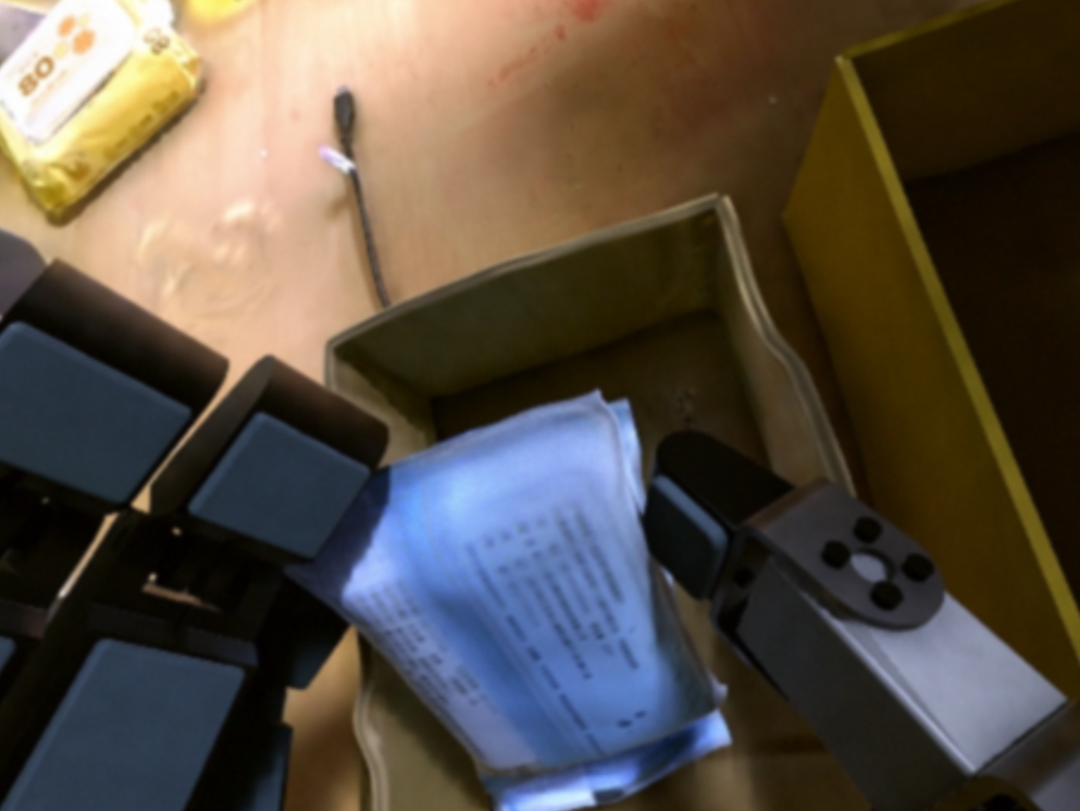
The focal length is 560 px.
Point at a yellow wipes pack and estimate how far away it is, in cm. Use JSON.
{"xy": [89, 113], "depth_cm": 33.0}
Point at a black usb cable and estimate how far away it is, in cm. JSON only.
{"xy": [344, 96], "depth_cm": 30.4}
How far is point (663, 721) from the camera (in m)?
0.143
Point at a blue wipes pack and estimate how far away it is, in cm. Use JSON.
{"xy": [506, 568], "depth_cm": 11.1}
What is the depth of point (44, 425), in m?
0.068
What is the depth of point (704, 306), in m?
0.215
